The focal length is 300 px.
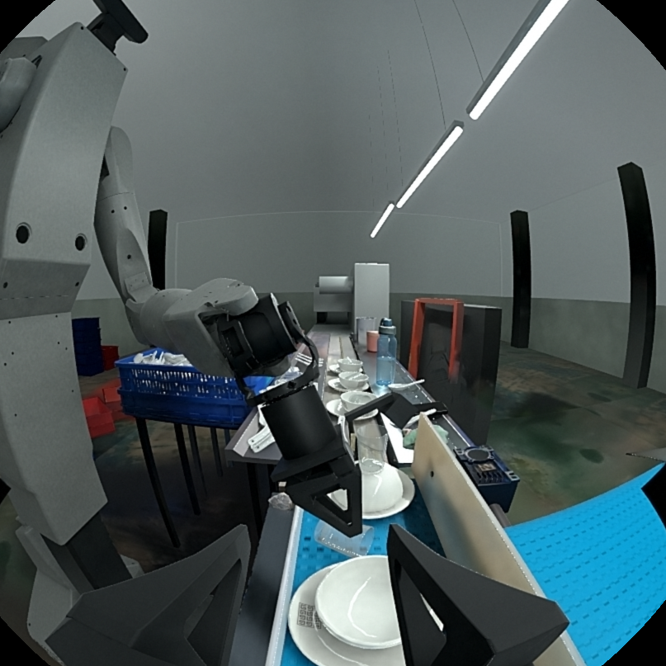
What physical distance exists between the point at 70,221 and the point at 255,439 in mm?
570

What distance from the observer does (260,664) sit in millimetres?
139

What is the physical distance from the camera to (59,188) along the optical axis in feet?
0.863

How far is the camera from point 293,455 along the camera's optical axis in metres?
0.244

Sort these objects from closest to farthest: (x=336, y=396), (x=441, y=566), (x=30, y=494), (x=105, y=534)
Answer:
(x=441, y=566) → (x=30, y=494) → (x=105, y=534) → (x=336, y=396)

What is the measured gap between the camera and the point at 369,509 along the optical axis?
0.382 metres

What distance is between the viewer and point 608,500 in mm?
300

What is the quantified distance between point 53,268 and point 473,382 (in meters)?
2.022

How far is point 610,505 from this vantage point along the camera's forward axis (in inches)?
11.28

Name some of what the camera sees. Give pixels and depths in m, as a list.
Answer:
- blue water bottle (388, 344): 1.058 m
- small drinking glass (376, 450): 0.405 m

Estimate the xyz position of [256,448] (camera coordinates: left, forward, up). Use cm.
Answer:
(16.3, 58.5, -24.6)

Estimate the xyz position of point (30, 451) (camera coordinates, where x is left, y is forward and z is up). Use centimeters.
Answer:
(45.8, 25.5, -18.1)

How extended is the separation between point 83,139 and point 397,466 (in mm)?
841

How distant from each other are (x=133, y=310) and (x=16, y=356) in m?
0.249

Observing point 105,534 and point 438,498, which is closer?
point 438,498

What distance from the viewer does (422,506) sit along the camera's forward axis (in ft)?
1.318

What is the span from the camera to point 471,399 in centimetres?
177.3

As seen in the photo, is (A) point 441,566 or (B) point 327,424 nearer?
(A) point 441,566
